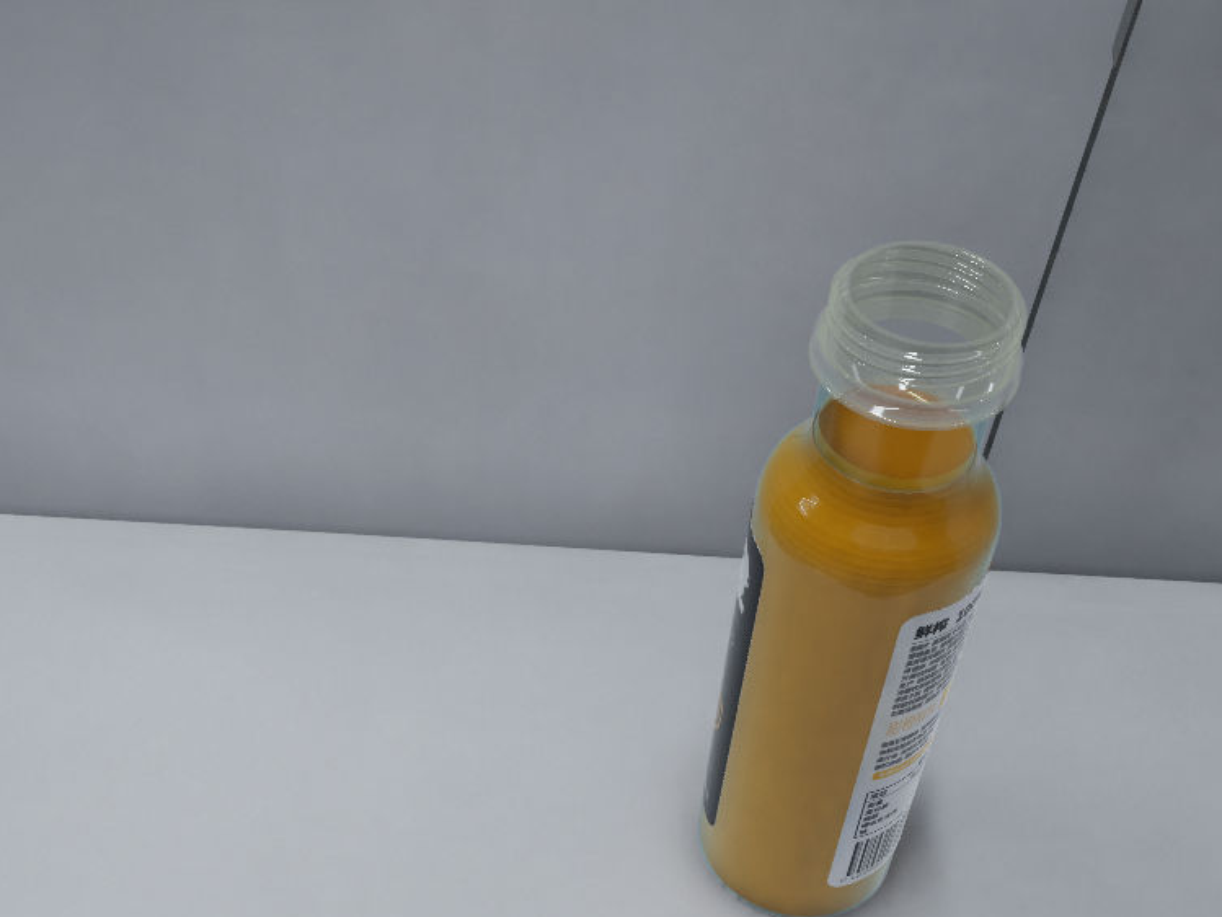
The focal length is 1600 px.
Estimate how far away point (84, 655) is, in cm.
49.2
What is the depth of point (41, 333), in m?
0.47
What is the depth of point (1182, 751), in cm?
46.9
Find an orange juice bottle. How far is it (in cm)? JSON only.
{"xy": [845, 741], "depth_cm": 37.1}
